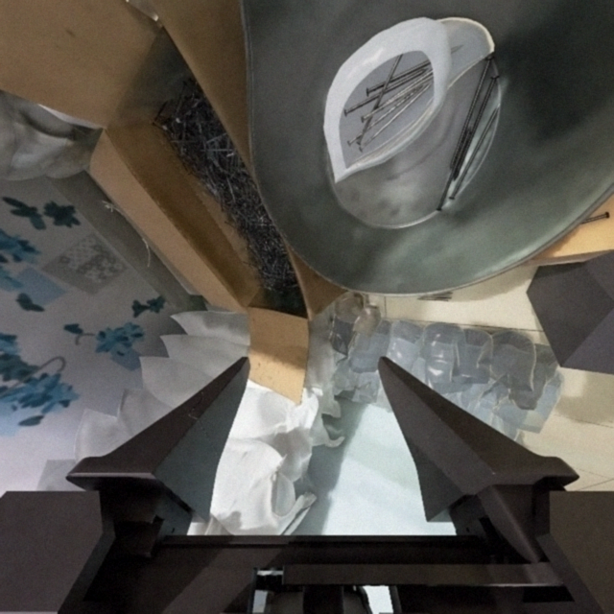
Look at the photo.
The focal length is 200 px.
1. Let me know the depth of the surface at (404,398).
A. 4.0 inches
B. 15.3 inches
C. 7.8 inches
A.
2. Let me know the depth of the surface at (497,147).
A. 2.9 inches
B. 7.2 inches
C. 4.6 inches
B.
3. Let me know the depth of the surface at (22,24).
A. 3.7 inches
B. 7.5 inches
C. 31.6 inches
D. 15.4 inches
B.
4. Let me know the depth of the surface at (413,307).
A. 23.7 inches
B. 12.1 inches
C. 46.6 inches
A.
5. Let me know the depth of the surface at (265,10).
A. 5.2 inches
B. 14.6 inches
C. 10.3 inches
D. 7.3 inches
A.
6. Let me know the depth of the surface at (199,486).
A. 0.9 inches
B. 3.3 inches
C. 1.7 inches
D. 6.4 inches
B.
